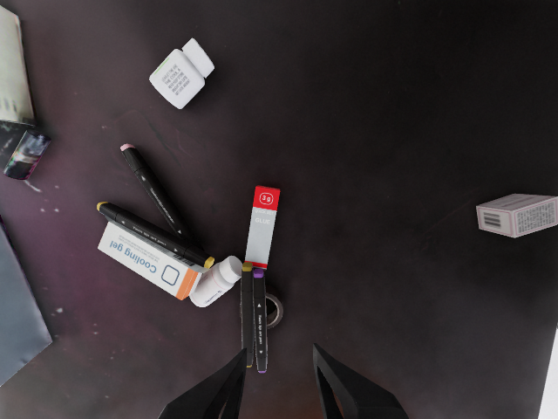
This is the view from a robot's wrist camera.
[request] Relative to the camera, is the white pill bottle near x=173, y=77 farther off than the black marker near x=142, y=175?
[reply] no
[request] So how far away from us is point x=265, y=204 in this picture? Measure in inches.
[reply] 7.2 in
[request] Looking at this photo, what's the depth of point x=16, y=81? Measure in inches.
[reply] 6.9 in
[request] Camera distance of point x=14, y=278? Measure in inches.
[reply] 8.4 in
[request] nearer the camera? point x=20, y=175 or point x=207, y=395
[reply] point x=207, y=395
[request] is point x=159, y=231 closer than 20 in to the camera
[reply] yes
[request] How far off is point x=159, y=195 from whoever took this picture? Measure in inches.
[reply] 7.6 in
